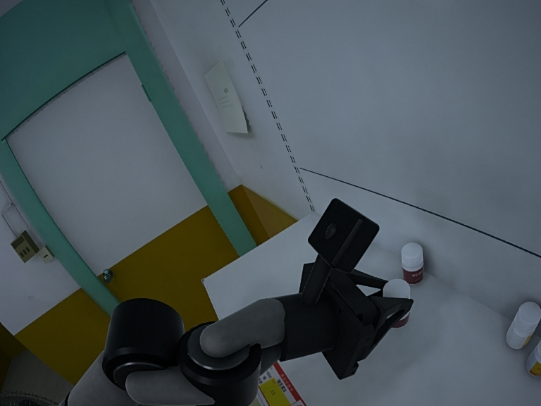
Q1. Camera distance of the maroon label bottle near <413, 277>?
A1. Roughly 32.2 centimeters.

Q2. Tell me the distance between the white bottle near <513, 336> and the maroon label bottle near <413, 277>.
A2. Roughly 16.3 centimeters.

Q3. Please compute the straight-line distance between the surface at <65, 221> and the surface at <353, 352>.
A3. Roughly 153.8 centimeters.

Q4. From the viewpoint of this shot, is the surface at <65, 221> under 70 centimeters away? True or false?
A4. False.

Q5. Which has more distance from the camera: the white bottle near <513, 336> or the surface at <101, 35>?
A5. The surface at <101, 35>.

